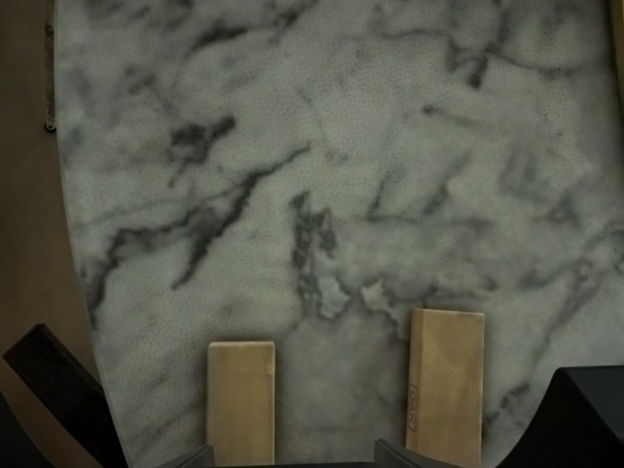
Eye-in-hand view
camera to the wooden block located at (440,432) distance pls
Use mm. ~193 millimetres.
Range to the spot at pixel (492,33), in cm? ~23.1 centimetres.
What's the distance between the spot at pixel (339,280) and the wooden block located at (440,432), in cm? ~6.8 centimetres.
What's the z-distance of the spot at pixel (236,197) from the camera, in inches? ~8.3 inches.
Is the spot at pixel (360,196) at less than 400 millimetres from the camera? Yes.
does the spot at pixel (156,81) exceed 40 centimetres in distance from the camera No.
